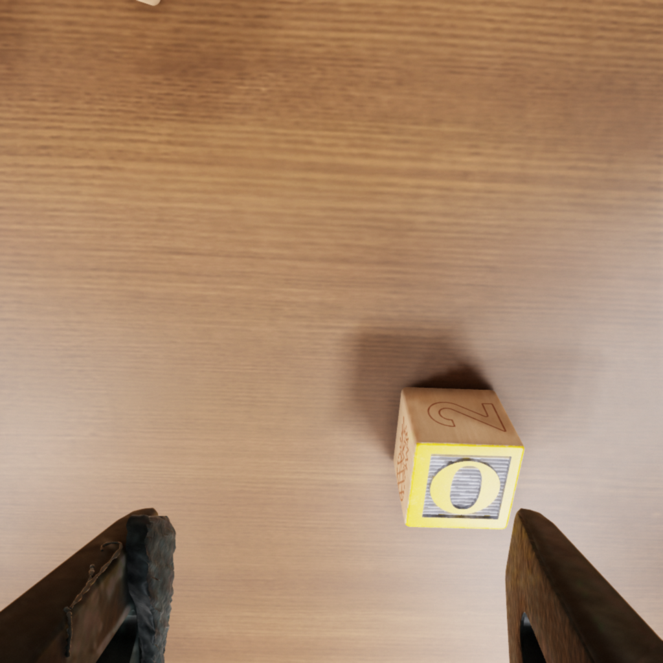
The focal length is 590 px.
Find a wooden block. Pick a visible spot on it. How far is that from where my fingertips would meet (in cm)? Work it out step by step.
Where the fingertips would meet: pixel (340, 555), depth ≈ 9.4 cm
Wooden block: pixel (441, 441), depth ≈ 15.9 cm
Ahead = object depth - fingertip depth = 15.9 - 9.4 = 6.5 cm
Right of the fingertips ≈ 2.8 cm
Down from the fingertips ≈ -0.6 cm
Straight-line distance = √(ahead² + right² + down²) = √(6.5² + 2.8² + (-0.6)²) = 7.1 cm
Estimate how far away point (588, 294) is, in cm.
17.4
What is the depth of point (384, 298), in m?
0.173
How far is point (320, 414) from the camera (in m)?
0.190
